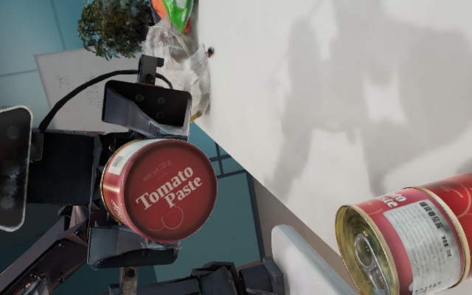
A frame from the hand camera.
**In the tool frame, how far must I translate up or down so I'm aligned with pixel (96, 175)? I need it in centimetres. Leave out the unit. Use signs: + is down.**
4.6

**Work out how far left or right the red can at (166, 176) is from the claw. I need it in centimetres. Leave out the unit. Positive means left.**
2.8

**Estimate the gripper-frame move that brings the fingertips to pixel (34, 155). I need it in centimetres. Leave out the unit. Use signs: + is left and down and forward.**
12.5, 2.5, 13.9

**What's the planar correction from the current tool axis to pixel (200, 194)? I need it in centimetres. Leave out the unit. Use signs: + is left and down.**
1.3, 2.2

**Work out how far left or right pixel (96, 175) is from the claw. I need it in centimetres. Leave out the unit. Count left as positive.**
9.3

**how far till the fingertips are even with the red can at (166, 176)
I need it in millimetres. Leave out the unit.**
87

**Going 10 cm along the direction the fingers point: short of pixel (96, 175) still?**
Yes

